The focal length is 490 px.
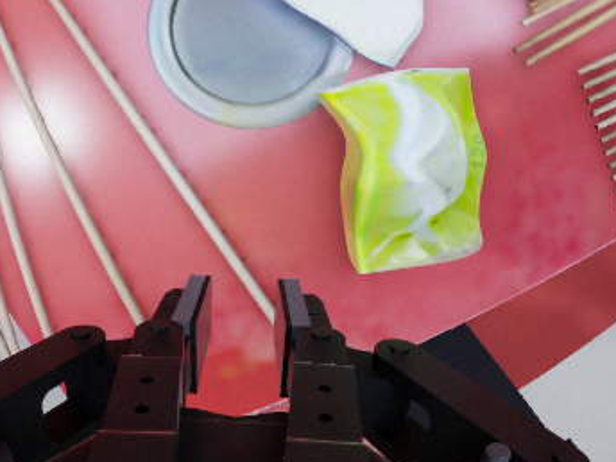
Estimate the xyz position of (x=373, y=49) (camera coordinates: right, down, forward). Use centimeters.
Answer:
(4.0, -10.6, 27.3)

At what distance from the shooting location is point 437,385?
0.322 ft

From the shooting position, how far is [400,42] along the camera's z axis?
0.899 feet

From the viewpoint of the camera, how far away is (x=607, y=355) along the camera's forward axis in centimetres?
126.4

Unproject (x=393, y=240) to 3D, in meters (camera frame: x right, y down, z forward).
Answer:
(0.046, 0.005, 0.261)

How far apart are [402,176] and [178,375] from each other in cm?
17.8

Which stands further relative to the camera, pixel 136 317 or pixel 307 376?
pixel 136 317

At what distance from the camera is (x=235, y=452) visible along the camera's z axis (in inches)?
2.95

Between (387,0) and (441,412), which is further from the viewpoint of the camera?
(387,0)

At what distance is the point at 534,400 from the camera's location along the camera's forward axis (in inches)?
50.25

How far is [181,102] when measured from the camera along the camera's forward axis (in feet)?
0.916

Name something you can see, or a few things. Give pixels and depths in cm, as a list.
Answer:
- chopstick (251,280): 30.8 cm
- white packaging (359,13): 26.7 cm
- green tissue packet (436,196): 24.1 cm

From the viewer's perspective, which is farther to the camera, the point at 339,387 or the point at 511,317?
the point at 511,317

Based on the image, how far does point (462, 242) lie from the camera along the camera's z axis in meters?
0.264

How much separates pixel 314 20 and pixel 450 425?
240mm

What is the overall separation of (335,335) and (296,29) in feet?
0.719

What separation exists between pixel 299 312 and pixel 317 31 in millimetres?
207

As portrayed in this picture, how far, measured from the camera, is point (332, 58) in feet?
0.919
